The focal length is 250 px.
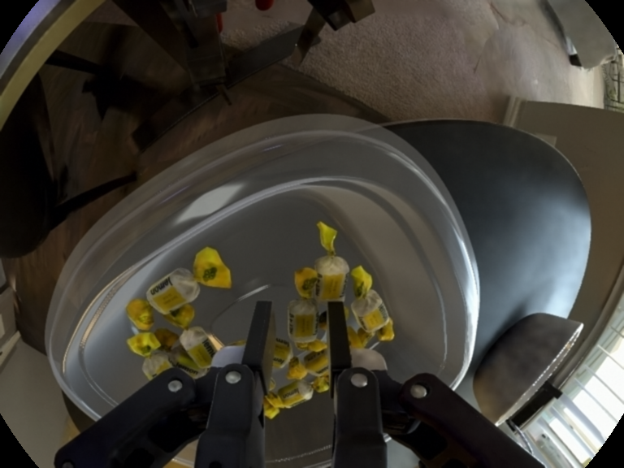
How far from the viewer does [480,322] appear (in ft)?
0.602

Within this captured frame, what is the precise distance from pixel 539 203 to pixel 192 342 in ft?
0.880

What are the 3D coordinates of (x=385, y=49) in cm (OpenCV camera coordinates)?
(27.4, -68.8, 71.6)

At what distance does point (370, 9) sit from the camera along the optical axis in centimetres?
12.2

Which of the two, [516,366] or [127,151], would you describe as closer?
[516,366]

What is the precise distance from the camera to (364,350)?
0.080 m

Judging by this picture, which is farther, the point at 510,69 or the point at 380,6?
the point at 510,69

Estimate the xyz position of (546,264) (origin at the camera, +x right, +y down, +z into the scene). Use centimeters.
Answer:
(26.8, 3.5, 19.2)

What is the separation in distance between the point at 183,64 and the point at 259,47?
0.400 m

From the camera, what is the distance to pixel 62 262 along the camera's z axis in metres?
0.708

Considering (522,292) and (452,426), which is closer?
(452,426)

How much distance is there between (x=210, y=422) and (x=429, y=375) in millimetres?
64

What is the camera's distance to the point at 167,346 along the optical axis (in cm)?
10.5

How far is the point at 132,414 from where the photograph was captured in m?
0.043

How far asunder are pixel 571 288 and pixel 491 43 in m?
1.252

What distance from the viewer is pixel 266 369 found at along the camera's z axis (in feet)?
0.255

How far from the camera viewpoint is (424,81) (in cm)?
79.1
